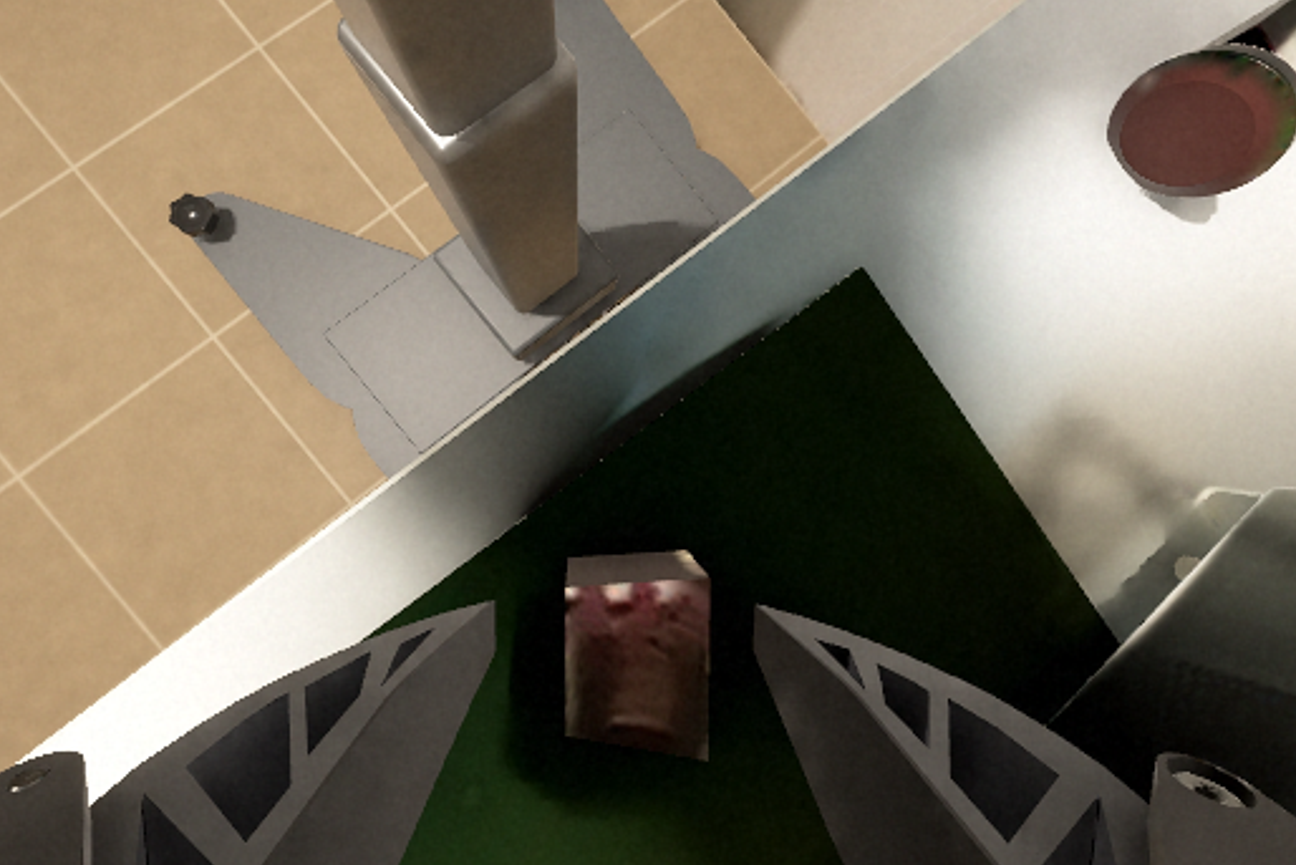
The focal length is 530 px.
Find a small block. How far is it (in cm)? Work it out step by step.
Position in the image: (624, 664)
Edge pixels: (565, 653), (708, 655)
Size in the image = √((708 − 565)² + (655 − 653)²) = 143 px
True size ≈ 2.9 cm
Depth = focal length × true size ÷ size in the image = 530 × 2.9 ÷ 143 = 10.7 cm
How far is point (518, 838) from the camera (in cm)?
12.7
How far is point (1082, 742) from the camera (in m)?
0.11
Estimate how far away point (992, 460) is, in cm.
14.4
